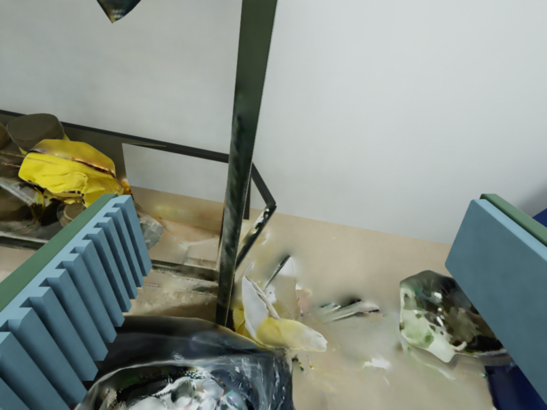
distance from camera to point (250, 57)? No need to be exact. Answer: 24 centimetres
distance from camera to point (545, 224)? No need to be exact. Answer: 83 centimetres
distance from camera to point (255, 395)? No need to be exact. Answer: 53 centimetres
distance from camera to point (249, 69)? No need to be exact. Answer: 25 centimetres
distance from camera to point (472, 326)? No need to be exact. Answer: 69 centimetres
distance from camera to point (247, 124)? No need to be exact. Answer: 29 centimetres
